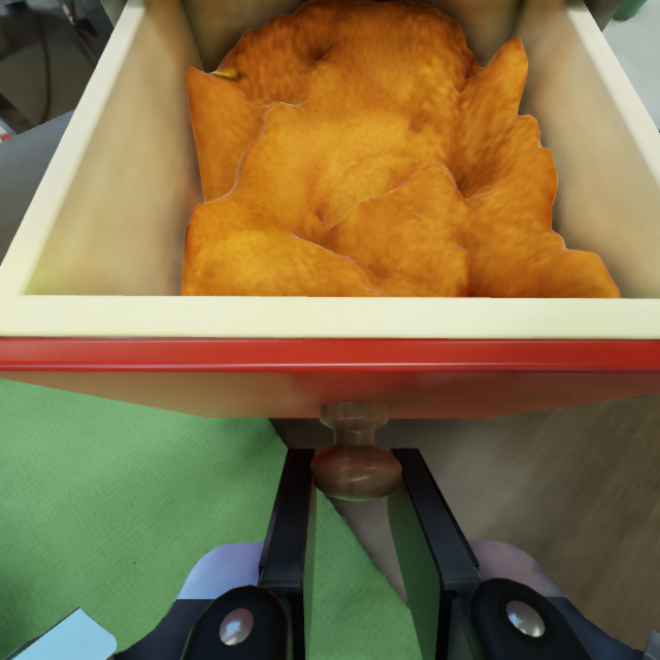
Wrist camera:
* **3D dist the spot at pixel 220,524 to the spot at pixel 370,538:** 2.3 inches
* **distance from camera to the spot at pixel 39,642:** 1.3 inches
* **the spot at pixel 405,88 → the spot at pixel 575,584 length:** 7.1 inches
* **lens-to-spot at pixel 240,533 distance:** 4.4 inches
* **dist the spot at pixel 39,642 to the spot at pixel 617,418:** 7.4 inches
